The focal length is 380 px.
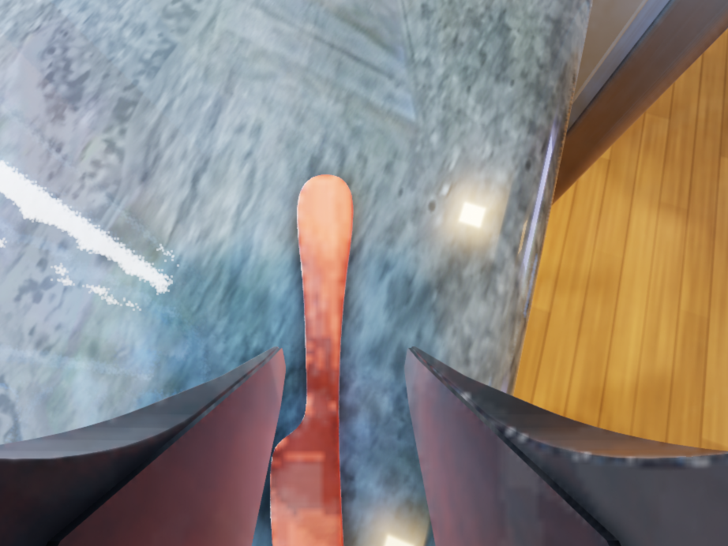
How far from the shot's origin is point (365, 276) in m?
0.147

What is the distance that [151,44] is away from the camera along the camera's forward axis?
18.4cm

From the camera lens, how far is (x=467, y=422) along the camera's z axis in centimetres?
6.5

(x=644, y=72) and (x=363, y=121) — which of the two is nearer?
(x=363, y=121)

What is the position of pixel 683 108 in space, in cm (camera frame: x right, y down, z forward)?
(108.3, -55.9, 135.7)

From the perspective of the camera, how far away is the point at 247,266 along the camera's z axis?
0.482ft

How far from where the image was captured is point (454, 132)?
17.1 cm

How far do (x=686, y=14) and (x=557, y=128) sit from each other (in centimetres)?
24.7

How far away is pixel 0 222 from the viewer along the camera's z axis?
0.491 feet

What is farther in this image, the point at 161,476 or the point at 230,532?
the point at 230,532

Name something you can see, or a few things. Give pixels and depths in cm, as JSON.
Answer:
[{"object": "orange plastic knife", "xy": [296, 537], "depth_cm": 11.5}]

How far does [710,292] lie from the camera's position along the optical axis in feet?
3.710

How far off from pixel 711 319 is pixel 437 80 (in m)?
1.329

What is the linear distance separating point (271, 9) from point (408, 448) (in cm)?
21.2

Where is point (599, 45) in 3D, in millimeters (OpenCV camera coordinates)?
(206, -200, 349)

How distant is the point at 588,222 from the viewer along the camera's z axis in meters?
1.195

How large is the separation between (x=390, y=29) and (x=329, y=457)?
0.194 metres

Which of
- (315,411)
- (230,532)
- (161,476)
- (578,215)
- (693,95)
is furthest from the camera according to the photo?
(693,95)
